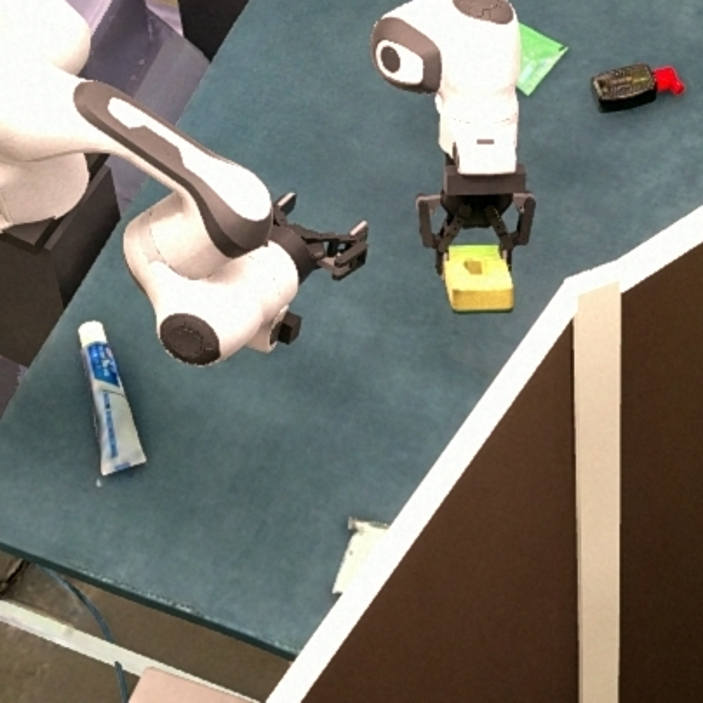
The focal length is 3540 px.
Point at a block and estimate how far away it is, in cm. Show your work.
Location: (479, 265)
Edges: (445, 280), (511, 280)
Apparent size = 511 − 445 = 66 px
True size ≈ 7.5 cm
Distance from the camera = focal length × true size / apparent size = 3540 × 7.5 / 66 = 402.3 cm
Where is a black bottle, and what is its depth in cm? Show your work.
Location: (620, 96)
Edges: (593, 96), (657, 80)
Apparent size = √((657 − 593)² + (96 − 80)²) = 66 px
True size ≈ 8.3 cm
Distance from the camera = focal length × true size / apparent size = 3540 × 8.3 / 66 = 445.2 cm
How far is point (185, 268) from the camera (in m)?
3.79
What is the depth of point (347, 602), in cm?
290.1
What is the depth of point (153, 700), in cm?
477.1
